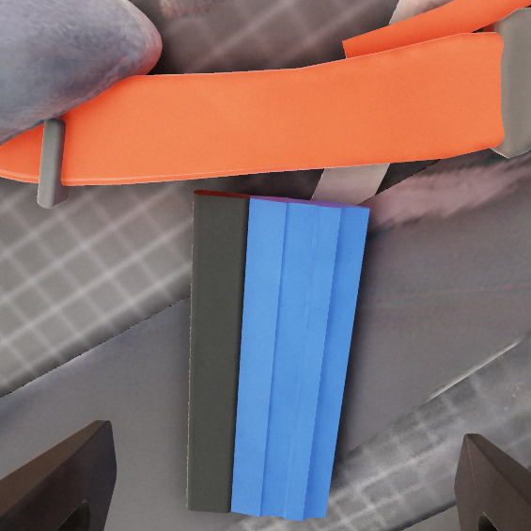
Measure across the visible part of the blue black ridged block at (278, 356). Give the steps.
Actual span ≈ 4.2 cm
Opposite edges: (190, 349), (347, 363)
Span in pixels = √((347 − 190)² + (363 − 349)²) = 158 px
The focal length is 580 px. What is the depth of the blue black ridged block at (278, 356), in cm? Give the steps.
Depth = focal length × actual span ÷ span in pixels = 580 × 4.2 ÷ 158 = 15.4 cm
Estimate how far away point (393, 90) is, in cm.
11.8
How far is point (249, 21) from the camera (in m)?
0.13
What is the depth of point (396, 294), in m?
0.15
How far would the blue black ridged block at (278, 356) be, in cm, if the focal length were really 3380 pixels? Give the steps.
Depth = focal length × actual span ÷ span in pixels = 3380 × 4.2 ÷ 158 = 89.8 cm
